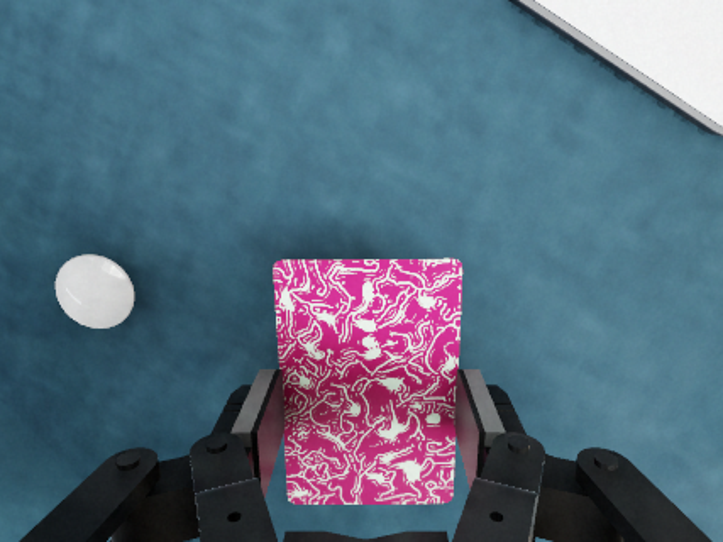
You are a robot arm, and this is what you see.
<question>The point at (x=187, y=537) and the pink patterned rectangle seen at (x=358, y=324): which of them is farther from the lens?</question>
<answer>The pink patterned rectangle seen at (x=358, y=324).</answer>
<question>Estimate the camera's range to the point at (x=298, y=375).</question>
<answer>Looks like 16.6 cm.</answer>
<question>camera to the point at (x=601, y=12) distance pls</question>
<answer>The depth is 16.7 cm.</answer>
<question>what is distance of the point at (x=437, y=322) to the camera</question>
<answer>I'd estimate 16.0 cm.</answer>
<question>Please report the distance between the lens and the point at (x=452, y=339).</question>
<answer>Around 16.1 cm.</answer>
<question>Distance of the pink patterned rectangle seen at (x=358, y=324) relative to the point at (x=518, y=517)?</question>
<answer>Close to 7.8 cm.</answer>
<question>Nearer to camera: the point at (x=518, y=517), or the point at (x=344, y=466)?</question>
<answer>The closer one is the point at (x=518, y=517).</answer>
